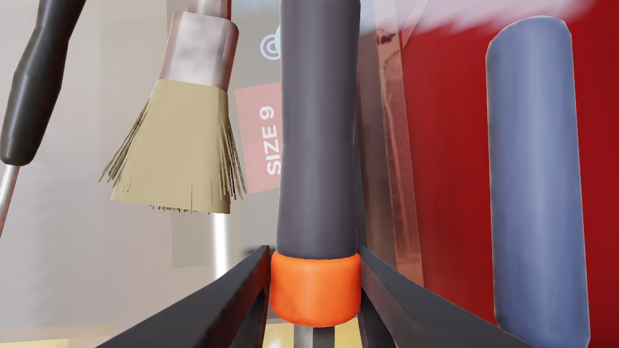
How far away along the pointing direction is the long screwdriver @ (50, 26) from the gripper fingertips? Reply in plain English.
I'd say 0.030 meters.

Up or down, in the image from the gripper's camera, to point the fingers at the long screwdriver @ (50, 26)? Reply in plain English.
Up, in its own frame.

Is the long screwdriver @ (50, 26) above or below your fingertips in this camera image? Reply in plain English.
In the camera image, the long screwdriver @ (50, 26) is above the fingertips.

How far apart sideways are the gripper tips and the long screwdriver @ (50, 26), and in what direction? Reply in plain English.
For the long screwdriver @ (50, 26): 0.095 meters to the left.

